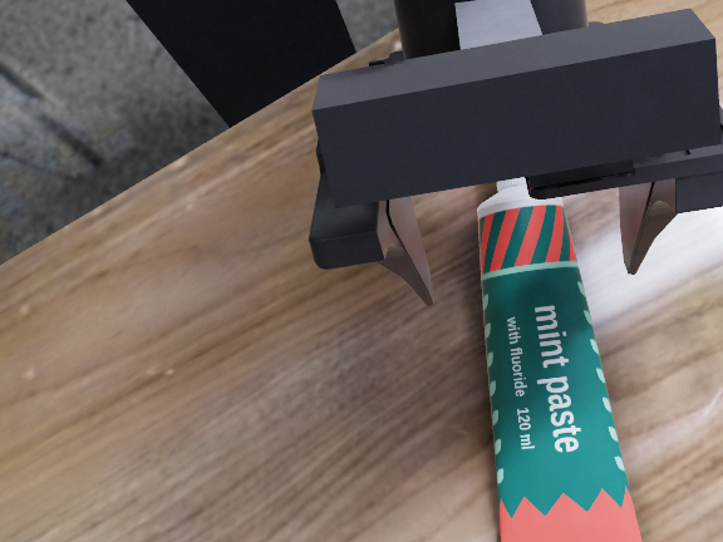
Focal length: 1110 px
From the lens, the point at column 286, row 319 is about 49.4 cm away.
In this photo, of the point at column 682, row 196 and the point at column 333, row 191, the more distant one is the point at column 682, row 196.
A string stretched from the point at column 375, row 349 to the point at column 662, row 147 would measure 24.9 cm.
